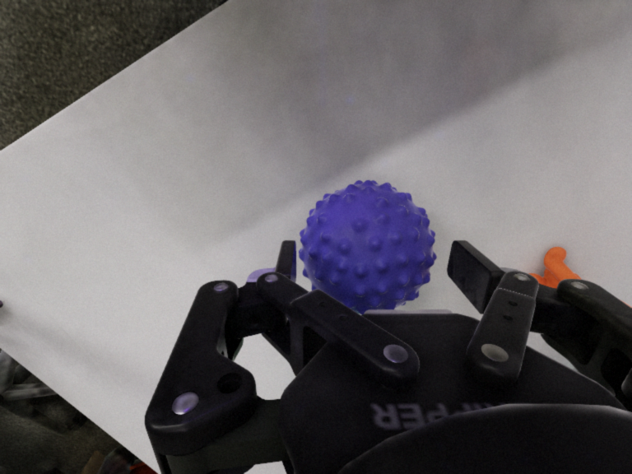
Prompt: Roughly how far is the point at (411,117) from the purple ball near (363,262) in the actual scene (centimetres)?
Response: About 11.3 cm.

Prompt: Tell me the distance from the viewpoint to the point at (610,53). Answer in centimetres.
Response: About 18.5 cm.

Prompt: Quick sanity check: the point at (586,257) more than 60 cm out from the camera? (Y/N)
Response: N.

